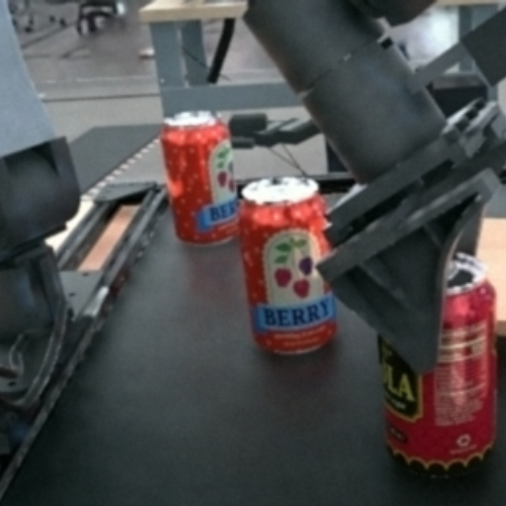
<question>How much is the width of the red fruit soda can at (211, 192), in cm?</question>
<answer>6.4 centimeters</answer>
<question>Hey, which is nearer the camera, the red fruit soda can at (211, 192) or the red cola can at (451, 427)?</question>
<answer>The red cola can</answer>
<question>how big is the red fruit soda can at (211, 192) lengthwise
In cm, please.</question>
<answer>13.3 centimeters</answer>
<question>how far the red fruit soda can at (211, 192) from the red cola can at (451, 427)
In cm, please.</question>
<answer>44.0 centimeters</answer>
